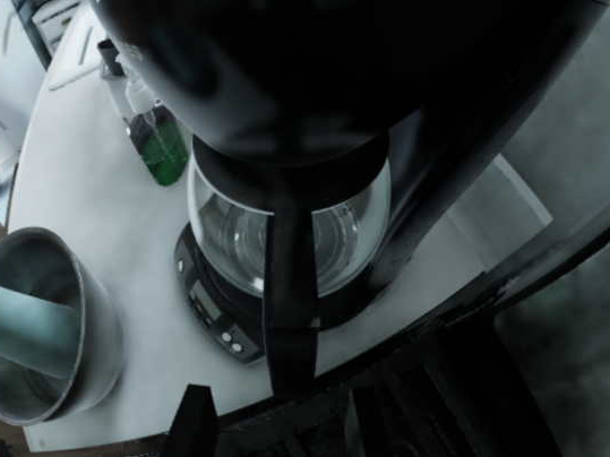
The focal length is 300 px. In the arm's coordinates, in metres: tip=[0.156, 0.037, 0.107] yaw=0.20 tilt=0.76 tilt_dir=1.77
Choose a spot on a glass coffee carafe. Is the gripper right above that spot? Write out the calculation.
Glass coffee carafe: at (226, 238)
Spot straight below the gripper: (286, 395)
Error right in the image ≈ -0.033 m
Error up in the image ≈ 0.081 m
Image right, in the arm's axes = (cos(yaw), sin(yaw)) = (cos(0.20), sin(0.20)) = (0.980, 0.199)
Image up, in the arm's axes = (-sin(yaw), cos(yaw)) = (-0.199, 0.980)
Move = error right × image right + error up × image up = -0.033 × (0.980, 0.199) + 0.081 × (-0.199, 0.980) = (-0.048, 0.073) m
Target = tip + move = (0.156, 0.037) + (-0.048, 0.073) = (0.108, 0.110) m
Distance to move = √((-0.048)² + 0.073²) = 0.087 m
Lined up (within 0.02 m)? 0.087 ≥ 0.02, so no
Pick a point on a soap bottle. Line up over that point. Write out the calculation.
Soap bottle: at (153, 137)
Spot straight below the gripper: (286, 395)
Error right in the image ≈ -0.148 m
Error up in the image ≈ 0.232 m
Image right, in the arm's axes = (cos(yaw), sin(yaw)) = (cos(0.20), sin(0.20)) = (0.980, 0.199)
Image up, in the arm's axes = (-sin(yaw), cos(yaw)) = (-0.199, 0.980)
Move = error right × image right + error up × image up = -0.148 × (0.980, 0.199) + 0.232 × (-0.199, 0.980) = (-0.191, 0.198) m
Target = tip + move = (0.156, 0.037) + (-0.191, 0.198) = (-0.035, 0.235) m
Distance to move = √((-0.191)² + 0.198²) = 0.275 m
Lined up before the move (within 0.02 m)? 0.275 ≥ 0.02, so no
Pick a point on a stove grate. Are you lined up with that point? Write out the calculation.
Stove grate: at (443, 369)
Spot straight below the gripper: (286, 395)
Error right in the image ≈ 0.140 m
Error up in the image ≈ 0.002 m
Image right, in the arm's axes = (cos(yaw), sin(yaw)) = (cos(0.20), sin(0.20)) = (0.980, 0.199)
Image up, in the arm's axes = (-sin(yaw), cos(yaw)) = (-0.199, 0.980)
Move = error right × image right + error up × image up = 0.140 × (0.980, 0.199) + 0.002 × (-0.199, 0.980) = (0.137, 0.030) m
Target = tip + move = (0.156, 0.037) + (0.137, 0.030) = (0.293, 0.067) m
Distance to move = √(0.137² + 0.030²) = 0.140 m
Lined up (within 0.02 m)? 0.140 ≥ 0.02, so no
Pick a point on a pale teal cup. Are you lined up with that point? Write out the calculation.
Pale teal cup: at (57, 335)
Spot straight below the gripper: (286, 395)
Error right in the image ≈ -0.226 m
Error up in the image ≈ 0.015 m
Image right, in the arm's axes = (cos(yaw), sin(yaw)) = (cos(0.20), sin(0.20)) = (0.980, 0.199)
Image up, in the arm's axes = (-sin(yaw), cos(yaw)) = (-0.199, 0.980)
Move = error right × image right + error up × image up = -0.226 × (0.980, 0.199) + 0.015 × (-0.199, 0.980) = (-0.224, -0.030) m
Target = tip + move = (0.156, 0.037) + (-0.224, -0.030) = (-0.068, 0.007) m
Distance to move = √((-0.224)² + (-0.030)²) = 0.226 m
Lined up (within 0.02 m)? 0.226 ≥ 0.02, so no
